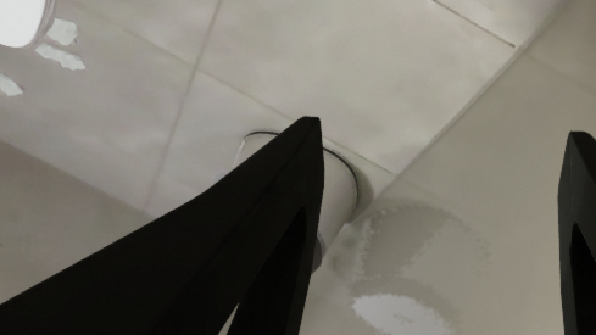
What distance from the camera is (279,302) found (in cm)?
10.7

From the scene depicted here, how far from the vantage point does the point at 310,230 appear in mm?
114

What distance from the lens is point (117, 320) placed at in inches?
2.50

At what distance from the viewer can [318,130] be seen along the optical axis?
0.115 meters

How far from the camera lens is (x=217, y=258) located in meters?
0.075

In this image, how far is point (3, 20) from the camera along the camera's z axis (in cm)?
120.7

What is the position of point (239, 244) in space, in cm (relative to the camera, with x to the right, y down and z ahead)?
(-0.6, 0.8, 8.1)

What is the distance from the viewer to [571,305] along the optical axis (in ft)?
0.336

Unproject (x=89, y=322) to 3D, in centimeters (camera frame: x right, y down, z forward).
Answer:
(-1.7, 1.2, 6.4)

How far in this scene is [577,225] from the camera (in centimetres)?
10.1

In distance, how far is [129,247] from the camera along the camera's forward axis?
0.248 feet
